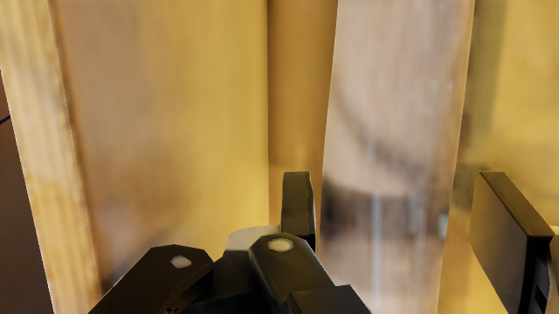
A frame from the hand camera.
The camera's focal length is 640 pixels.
- What is the depth value of the surface at (260, 247)?
- In this image, the depth of the surface at (260, 247) is roughly 12.2 centimeters.
- What is the depth value of the surface at (395, 132)?
- In this image, the depth of the surface at (395, 132) is roughly 13.7 centimeters.
- What is the depth value of the surface at (434, 108)?
- In this image, the depth of the surface at (434, 108) is roughly 13.5 centimeters.
- What is the depth value of the surface at (438, 19)?
- In this image, the depth of the surface at (438, 19) is roughly 12.7 centimeters.
- What is the depth value of the surface at (88, 104)?
- In this image, the depth of the surface at (88, 104) is roughly 10.2 centimeters.
- What is the depth value of the surface at (417, 175)?
- In this image, the depth of the surface at (417, 175) is roughly 14.2 centimeters.
- Distance of the surface at (87, 17) from the lens?
- The surface at (87, 17) has a depth from the camera of 9.8 centimeters.
